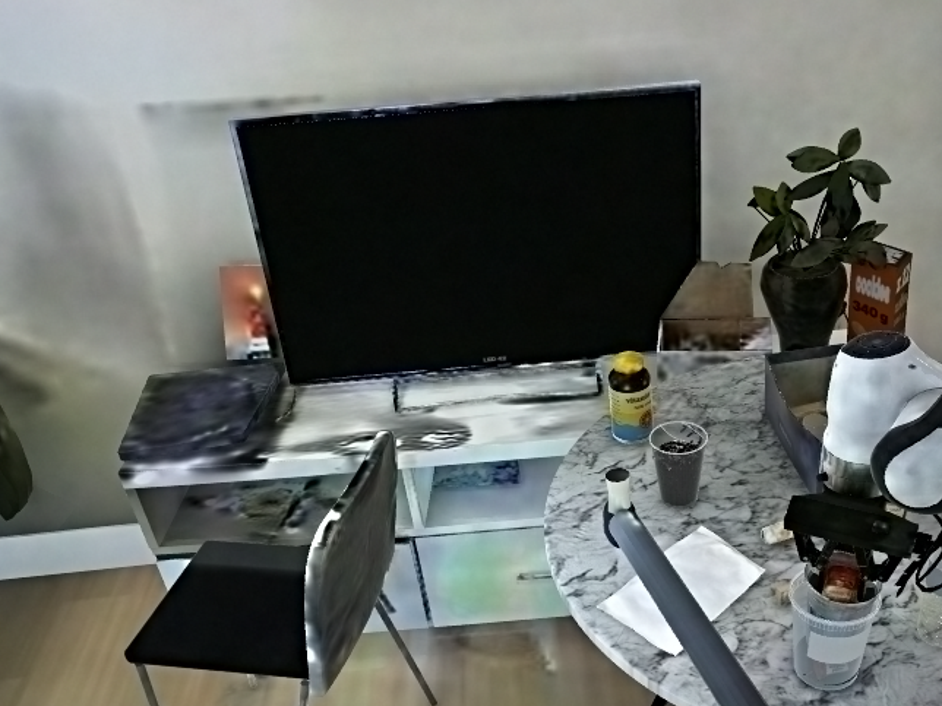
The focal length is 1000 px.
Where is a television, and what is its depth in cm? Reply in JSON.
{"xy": [590, 180], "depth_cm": 208.0}
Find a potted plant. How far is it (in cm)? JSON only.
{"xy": [816, 281], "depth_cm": 208.2}
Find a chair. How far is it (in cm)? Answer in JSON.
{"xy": [272, 636], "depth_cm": 187.8}
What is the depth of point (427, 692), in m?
2.309
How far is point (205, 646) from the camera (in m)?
1.867
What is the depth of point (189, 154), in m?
2.201
